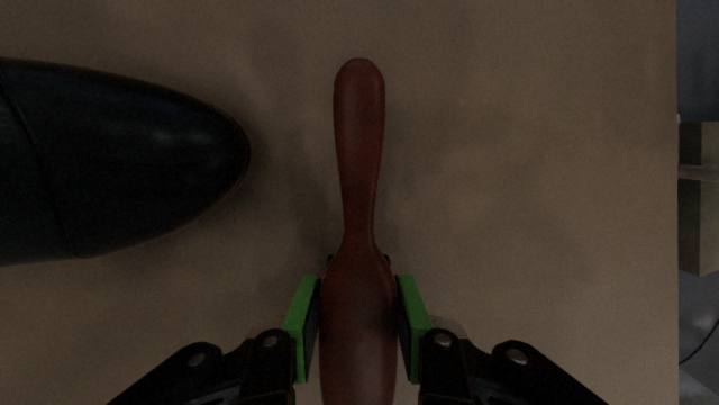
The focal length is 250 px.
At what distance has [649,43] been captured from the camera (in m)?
0.118

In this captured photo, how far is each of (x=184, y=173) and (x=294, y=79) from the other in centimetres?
6.6

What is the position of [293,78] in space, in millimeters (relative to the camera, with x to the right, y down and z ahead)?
(-32, -60, 122)

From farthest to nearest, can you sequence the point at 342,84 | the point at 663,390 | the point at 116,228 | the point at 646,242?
the point at 663,390 > the point at 646,242 > the point at 116,228 > the point at 342,84

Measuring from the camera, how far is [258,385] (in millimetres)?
61

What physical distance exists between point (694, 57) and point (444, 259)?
1.524 metres

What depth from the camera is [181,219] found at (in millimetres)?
111

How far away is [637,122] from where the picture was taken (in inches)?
4.95

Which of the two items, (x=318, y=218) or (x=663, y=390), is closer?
(x=318, y=218)

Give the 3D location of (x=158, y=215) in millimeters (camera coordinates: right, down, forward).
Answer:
(-84, 5, 105)

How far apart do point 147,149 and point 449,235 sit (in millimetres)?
141

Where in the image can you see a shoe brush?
(361, 272)

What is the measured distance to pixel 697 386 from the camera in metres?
0.361

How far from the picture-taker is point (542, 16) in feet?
0.378

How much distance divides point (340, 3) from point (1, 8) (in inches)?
6.14

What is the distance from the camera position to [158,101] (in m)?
0.092

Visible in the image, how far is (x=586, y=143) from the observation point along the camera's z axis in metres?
0.128

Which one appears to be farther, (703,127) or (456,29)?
(703,127)
